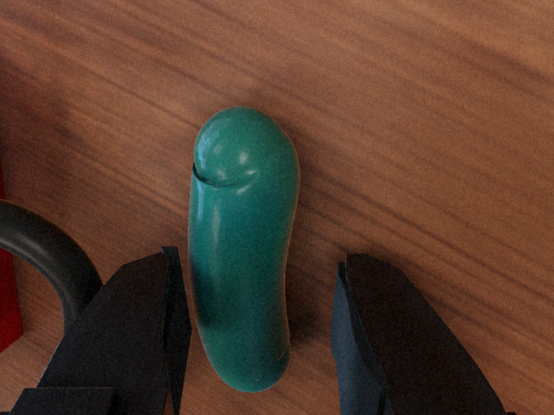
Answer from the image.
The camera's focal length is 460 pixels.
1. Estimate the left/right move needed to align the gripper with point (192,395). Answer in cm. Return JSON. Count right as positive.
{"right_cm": -2}
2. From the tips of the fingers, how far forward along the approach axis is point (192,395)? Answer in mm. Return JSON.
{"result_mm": 25}
